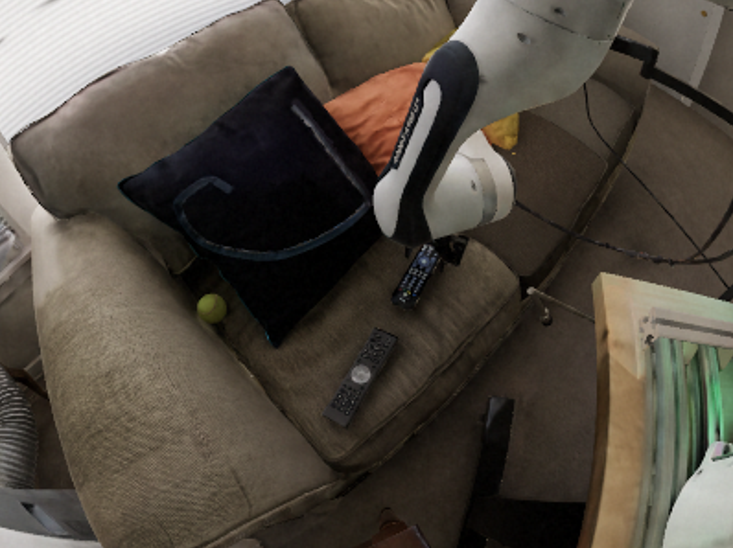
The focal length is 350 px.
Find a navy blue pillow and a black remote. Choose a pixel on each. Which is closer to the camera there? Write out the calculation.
Navy blue pillow: at (247, 186), depth ≈ 55.2 cm
Black remote: at (418, 271), depth ≈ 67.8 cm
Comparison: 55.2 < 67.8
Answer: navy blue pillow
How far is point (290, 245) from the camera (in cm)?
59.3
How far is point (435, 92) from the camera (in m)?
0.246
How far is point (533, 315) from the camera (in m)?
1.069
